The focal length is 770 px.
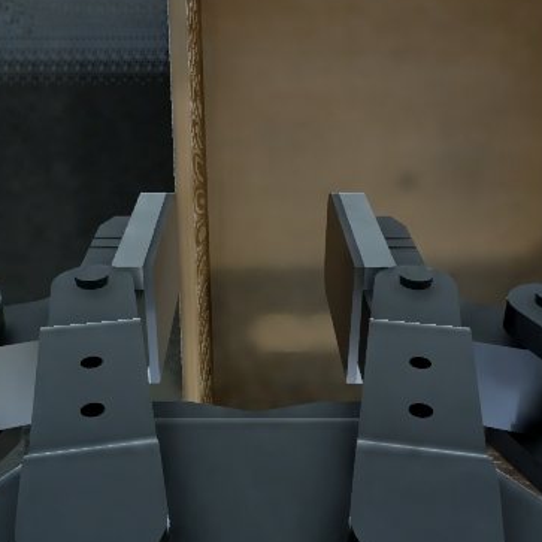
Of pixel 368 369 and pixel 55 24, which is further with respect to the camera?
pixel 55 24

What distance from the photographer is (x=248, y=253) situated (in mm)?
296

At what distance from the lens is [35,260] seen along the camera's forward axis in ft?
0.944

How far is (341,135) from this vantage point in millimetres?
297

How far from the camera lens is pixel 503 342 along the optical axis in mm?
110

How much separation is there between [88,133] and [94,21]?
41 mm

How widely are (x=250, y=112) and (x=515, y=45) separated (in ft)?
0.348

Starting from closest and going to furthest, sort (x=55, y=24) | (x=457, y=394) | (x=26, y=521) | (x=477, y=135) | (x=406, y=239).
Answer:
(x=26, y=521), (x=457, y=394), (x=406, y=239), (x=55, y=24), (x=477, y=135)

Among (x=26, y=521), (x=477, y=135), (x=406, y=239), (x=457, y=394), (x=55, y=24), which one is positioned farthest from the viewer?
(x=477, y=135)

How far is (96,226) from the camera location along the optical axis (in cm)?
29.0

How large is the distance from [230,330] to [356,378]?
0.169 m

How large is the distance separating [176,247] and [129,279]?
0.138 ft

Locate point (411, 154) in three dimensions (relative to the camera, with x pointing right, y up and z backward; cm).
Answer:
(5.4, 4.5, -30.1)

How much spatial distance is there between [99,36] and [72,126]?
34mm

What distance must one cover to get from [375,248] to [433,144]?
0.185 meters

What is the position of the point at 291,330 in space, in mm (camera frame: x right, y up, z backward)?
(8, -23, -301)

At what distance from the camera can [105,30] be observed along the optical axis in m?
0.284

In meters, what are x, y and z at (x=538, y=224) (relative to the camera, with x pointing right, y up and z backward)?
(0.106, 0.018, -0.309)

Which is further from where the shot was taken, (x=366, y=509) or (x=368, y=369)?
(x=368, y=369)

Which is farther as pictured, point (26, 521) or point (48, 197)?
point (48, 197)

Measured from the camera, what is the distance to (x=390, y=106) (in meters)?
0.298

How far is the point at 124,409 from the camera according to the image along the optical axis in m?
0.077

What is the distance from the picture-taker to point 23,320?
113 mm
